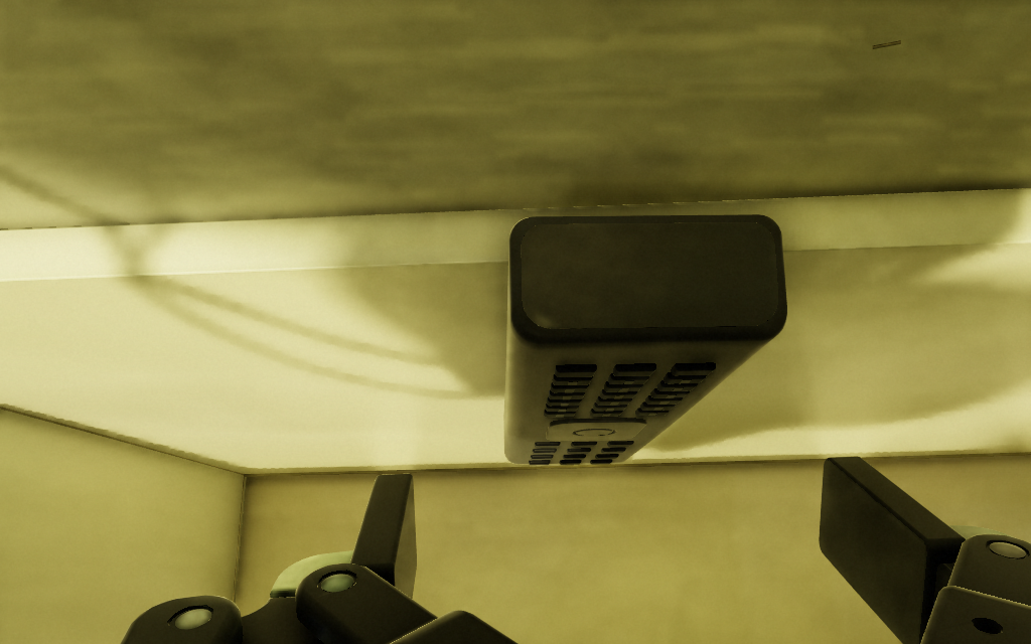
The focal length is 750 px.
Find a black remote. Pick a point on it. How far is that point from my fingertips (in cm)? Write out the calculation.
Where the fingertips would meet: at (608, 486), depth ≈ 16.9 cm
Black remote: at (623, 370), depth ≈ 15.7 cm
Ahead = object depth − fingertip depth = 15.7 − 16.9 = -1.2 cm
Right of the fingertips ≈ 0.2 cm
Down from the fingertips ≈ -2.7 cm
Total distance = √(ahead² + right² + down²) = √((-1.2)² + 0.2² + (-2.7)²) = 3.0 cm
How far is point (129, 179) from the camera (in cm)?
15.6
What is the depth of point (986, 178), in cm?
16.3
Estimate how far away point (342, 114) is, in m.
0.135
